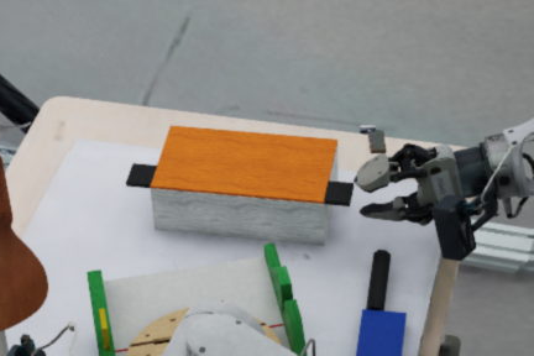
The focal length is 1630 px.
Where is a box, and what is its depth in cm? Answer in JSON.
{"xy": [198, 184], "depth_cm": 194.4}
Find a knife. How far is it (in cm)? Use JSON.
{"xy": [376, 299], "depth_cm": 185.6}
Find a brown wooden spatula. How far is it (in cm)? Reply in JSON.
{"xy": [4, 299], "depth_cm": 160.9}
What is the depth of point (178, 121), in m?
2.189
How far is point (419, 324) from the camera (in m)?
1.852
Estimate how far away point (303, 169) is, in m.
1.955
